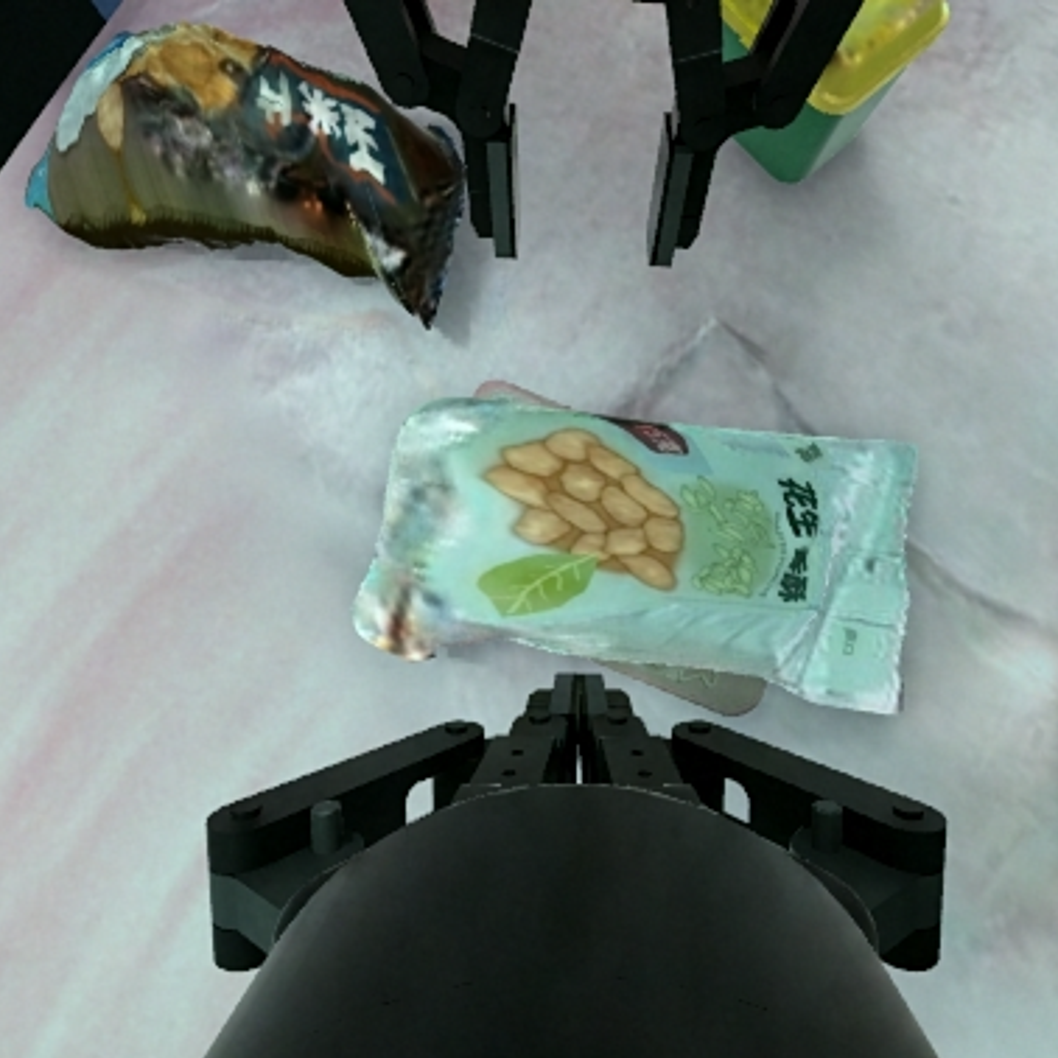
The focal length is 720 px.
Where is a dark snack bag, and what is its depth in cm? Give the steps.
Pixel: (242, 144)
Edges: (61, 113), (461, 211)
Size in the image = sqrt((461 - 61)**2 + (211 - 113)**2) = 412 px
Actual size ~ 17.5 cm
Depth = focal length * actual size / size in the image = 720 * 17.5 / 412 = 30.6 cm
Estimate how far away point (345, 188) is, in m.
0.309
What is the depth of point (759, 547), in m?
0.276
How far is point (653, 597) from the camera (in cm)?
27.4
